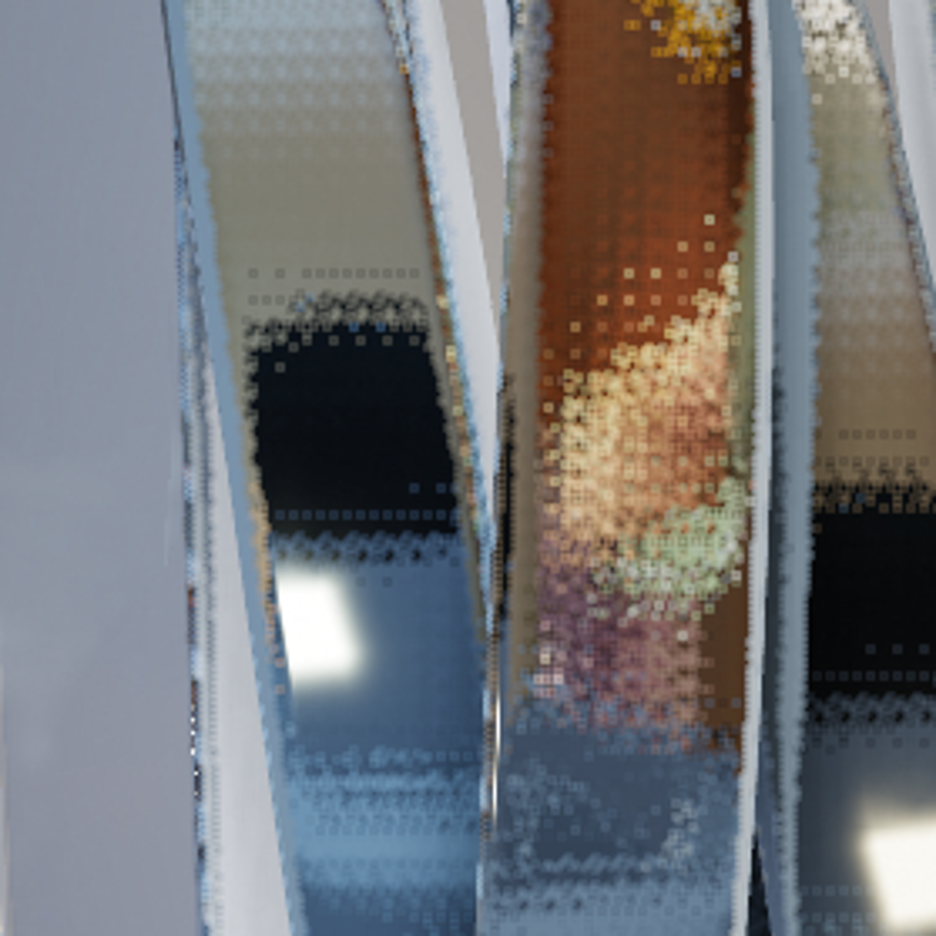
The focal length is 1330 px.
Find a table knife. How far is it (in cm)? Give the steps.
Position in the image: (612, 645)
Edges: (490, 593), (764, 605)
Size in pixels = √((764 - 490)² + (605 - 593)²) = 274 px
Real size ≈ 1.9 cm
Depth = focal length · real size / size in pixels = 1330 · 1.9 / 274 = 9.2 cm
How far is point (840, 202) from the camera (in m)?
0.105
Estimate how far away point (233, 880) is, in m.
0.109
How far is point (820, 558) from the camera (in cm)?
10.2
